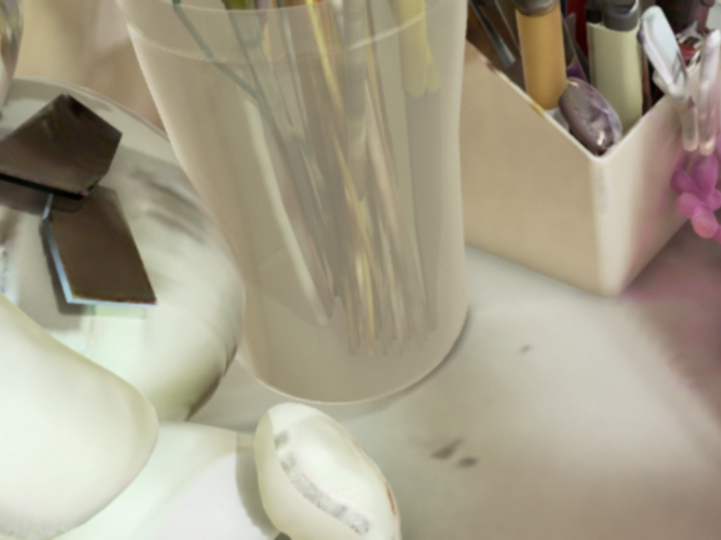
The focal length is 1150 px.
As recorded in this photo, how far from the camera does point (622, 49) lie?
409mm

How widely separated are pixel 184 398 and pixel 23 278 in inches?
2.83

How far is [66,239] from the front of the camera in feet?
1.044

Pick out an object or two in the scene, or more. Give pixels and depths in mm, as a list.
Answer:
- translucent container (343, 123): 325 mm

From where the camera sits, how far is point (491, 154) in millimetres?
431

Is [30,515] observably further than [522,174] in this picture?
No

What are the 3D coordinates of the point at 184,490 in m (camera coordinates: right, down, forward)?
(-0.052, 0.066, 0.341)

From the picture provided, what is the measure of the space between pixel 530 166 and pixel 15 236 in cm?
18.9

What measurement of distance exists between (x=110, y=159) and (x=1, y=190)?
0.035 meters

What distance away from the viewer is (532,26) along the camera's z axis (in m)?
0.367

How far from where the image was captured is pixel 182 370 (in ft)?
1.191

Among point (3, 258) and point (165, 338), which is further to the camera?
point (165, 338)

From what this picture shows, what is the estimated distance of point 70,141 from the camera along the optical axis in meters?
0.310

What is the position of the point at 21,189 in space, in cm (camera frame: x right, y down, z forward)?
(-9.7, -2.3, 32.7)

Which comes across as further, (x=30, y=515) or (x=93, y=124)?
(x=93, y=124)

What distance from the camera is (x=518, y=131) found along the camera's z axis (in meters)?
0.413

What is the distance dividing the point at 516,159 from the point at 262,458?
6.42 inches

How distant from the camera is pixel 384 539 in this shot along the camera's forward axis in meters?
0.318
